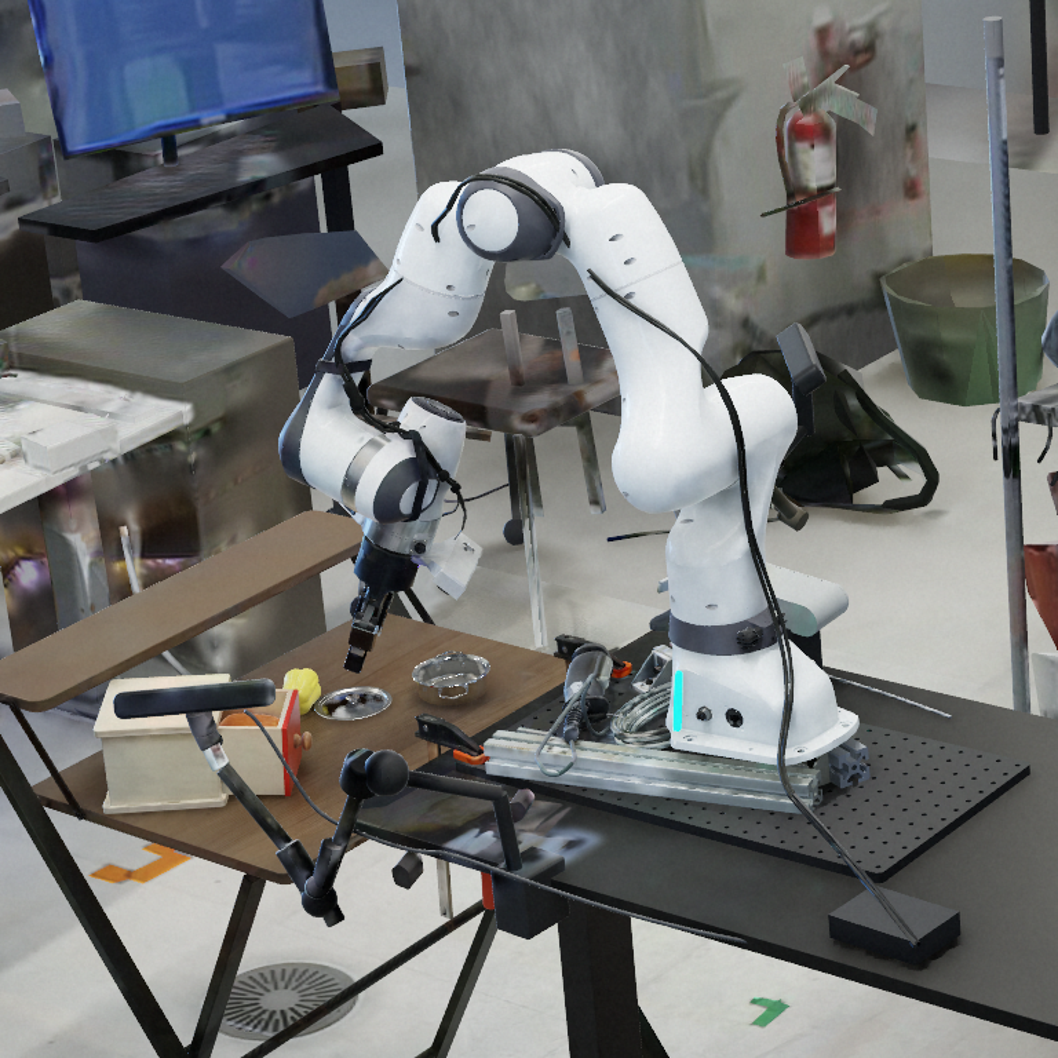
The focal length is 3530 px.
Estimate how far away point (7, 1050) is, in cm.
518.9
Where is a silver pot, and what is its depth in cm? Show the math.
Location: (459, 677)
Opposite edges: (413, 677), (487, 677)
Size in pixels = 487 - 413 = 74 px
True size: about 9.4 cm
Distance = focal length * true size / size in pixels = 3530 * 9.4 / 74 = 448.4 cm
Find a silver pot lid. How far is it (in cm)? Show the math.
Location: (346, 699)
Opposite edges: (314, 708), (391, 697)
Size in pixels = sqrt((391 - 314)^2 + (708 - 697)^2) = 78 px
True size: about 9.9 cm
Distance = focal length * true size / size in pixels = 3530 * 9.9 / 78 = 448.0 cm
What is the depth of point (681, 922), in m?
3.742
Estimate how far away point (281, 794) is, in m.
4.256
